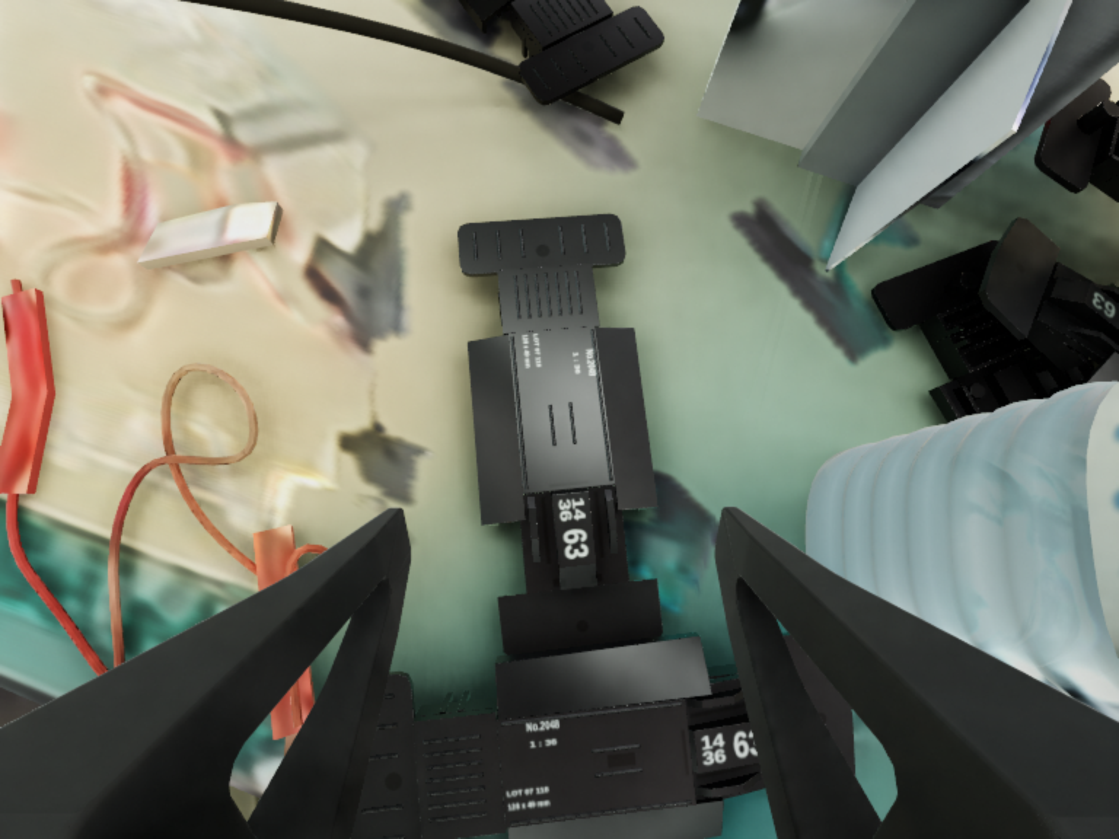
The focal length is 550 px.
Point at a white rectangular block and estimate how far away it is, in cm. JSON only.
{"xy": [244, 227], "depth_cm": 16.9}
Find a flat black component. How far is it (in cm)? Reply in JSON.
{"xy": [574, 433], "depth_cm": 15.0}
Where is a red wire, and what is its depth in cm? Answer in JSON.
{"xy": [29, 373], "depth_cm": 15.9}
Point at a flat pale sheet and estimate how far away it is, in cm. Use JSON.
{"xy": [995, 85], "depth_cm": 12.1}
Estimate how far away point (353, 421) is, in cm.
16.4
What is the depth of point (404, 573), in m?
0.116
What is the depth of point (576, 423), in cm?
15.1
